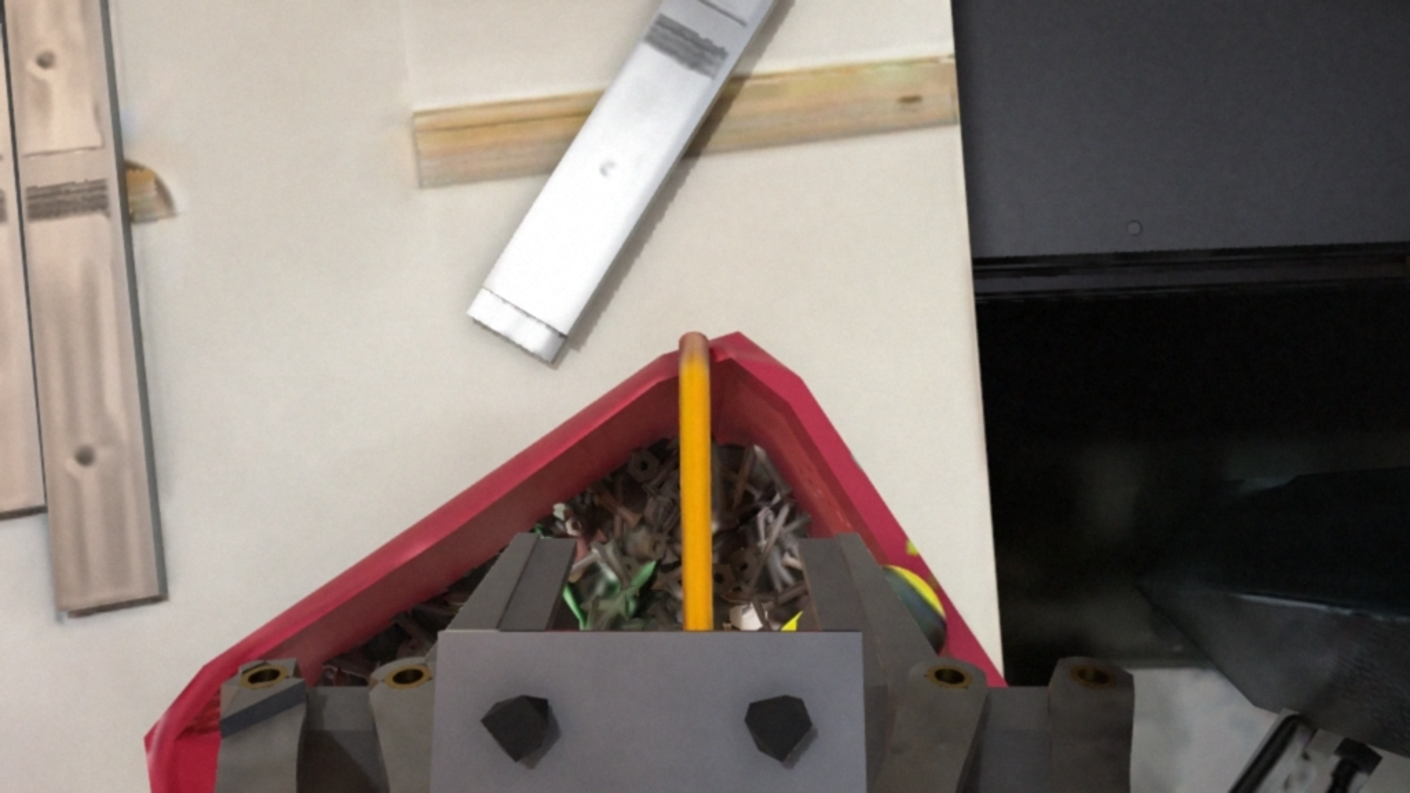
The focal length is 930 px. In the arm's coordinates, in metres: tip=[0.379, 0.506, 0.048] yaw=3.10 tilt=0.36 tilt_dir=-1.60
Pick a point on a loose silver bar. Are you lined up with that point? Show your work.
Loose silver bar: at (675, 105)
Going straight down, the gripper lands at: (691, 570)
Offset right in the picture ≈ -0.007 m
Offset up in the picture ≈ 0.149 m
Picture right, in the arm's axes = (cos(yaw), sin(yaw)) = (cos(3.10), sin(3.10)) = (-0.999, 0.042)
Picture up, in the arm's axes = (-sin(yaw), cos(yaw)) = (-0.042, -0.999)
Move = offset right × picture right + offset up × picture up = -0.007 × (-0.999, 0.042) + 0.149 × (-0.042, -0.999) = (0.001, -0.149) m
Target = tip + move = (0.379, 0.506) + (0.001, -0.149) = (0.380, 0.357) m
Distance to move = √(0.001² + (-0.149)²) = 0.149 m
Lined up (within 0.02 m)? 0.149 ≥ 0.02, so no
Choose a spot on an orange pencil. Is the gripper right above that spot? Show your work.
Orange pencil: at (697, 446)
Going straight down, the gripper lands at: (691, 570)
Offset right in the picture ≈ 0.001 m
Offset up in the picture ≈ 0.031 m
Picture right, in the arm's axes = (cos(yaw), sin(yaw)) = (cos(3.10), sin(3.10)) = (-0.999, 0.042)
Picture up, in the arm's axes = (-sin(yaw), cos(yaw)) = (-0.042, -0.999)
Move = offset right × picture right + offset up × picture up = 0.001 × (-0.999, 0.042) + 0.031 × (-0.042, -0.999) = (-0.002, -0.031) m
Target = tip + move = (0.379, 0.506) + (-0.002, -0.031) = (0.377, 0.475) m
Distance to move = √((-0.002)² + (-0.031)²) = 0.031 m
Lined up (within 0.02 m)? 0.031 ≥ 0.02, so no
